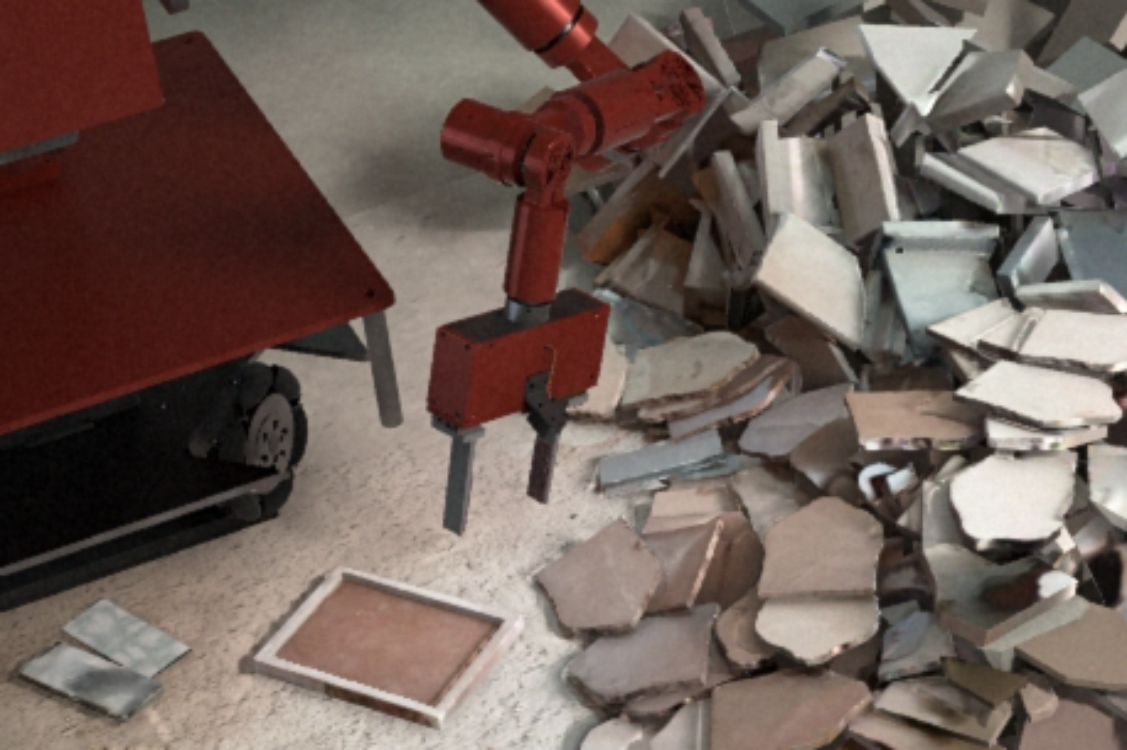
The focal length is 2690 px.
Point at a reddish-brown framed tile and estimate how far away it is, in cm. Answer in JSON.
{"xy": [370, 652], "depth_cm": 228.0}
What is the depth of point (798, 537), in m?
2.25
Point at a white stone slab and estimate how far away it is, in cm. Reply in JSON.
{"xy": [1034, 392], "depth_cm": 226.5}
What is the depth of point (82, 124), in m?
2.22
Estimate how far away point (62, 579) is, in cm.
239.3
